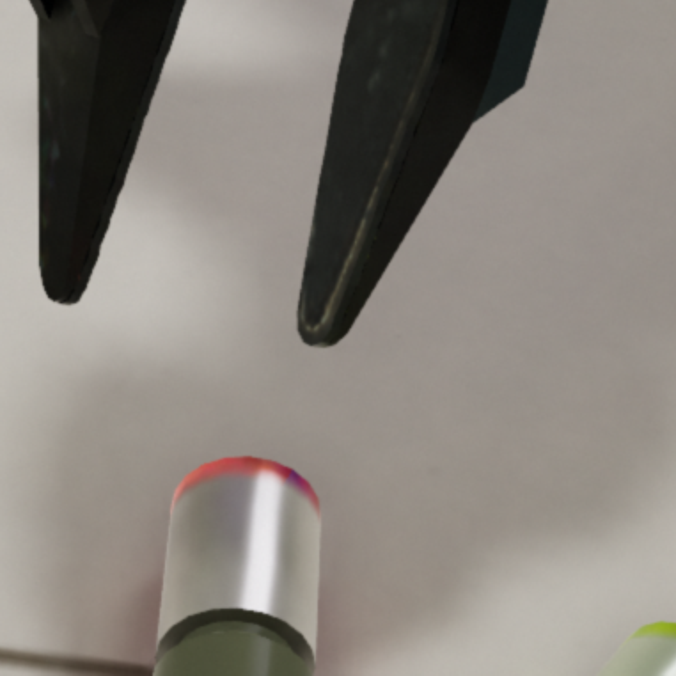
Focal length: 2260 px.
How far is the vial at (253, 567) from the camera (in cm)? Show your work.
Real span: about 1.9 cm
Edge pixels: (165, 564), (319, 570)
Span in pixels = sqrt((319 - 165)^2 + (570 - 564)^2) = 154 px
Depth = focal length * real span / span in pixels = 2260 * 1.9 / 154 = 27.9 cm
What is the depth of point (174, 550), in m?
0.284
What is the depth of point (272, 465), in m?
0.289
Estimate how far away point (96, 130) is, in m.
0.231
